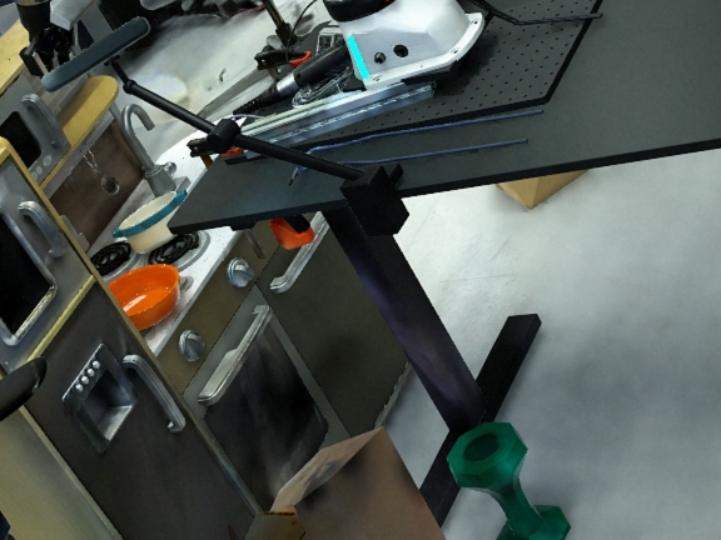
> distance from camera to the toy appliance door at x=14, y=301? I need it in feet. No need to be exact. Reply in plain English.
The camera is 8 ft from the toy appliance door at x=14, y=301.
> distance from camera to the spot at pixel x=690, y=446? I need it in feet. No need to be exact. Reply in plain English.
The camera is 9 ft from the spot at pixel x=690, y=446.
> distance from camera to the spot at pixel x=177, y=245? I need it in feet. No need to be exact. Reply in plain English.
The camera is 10 ft from the spot at pixel x=177, y=245.
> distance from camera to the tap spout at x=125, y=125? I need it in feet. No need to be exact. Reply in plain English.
The camera is 10 ft from the tap spout at x=125, y=125.
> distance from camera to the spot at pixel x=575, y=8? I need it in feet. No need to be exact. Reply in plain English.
The camera is 9 ft from the spot at pixel x=575, y=8.
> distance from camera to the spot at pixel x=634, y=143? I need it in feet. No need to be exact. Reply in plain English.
The camera is 7 ft from the spot at pixel x=634, y=143.
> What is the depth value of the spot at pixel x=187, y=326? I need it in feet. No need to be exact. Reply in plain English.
9 ft.
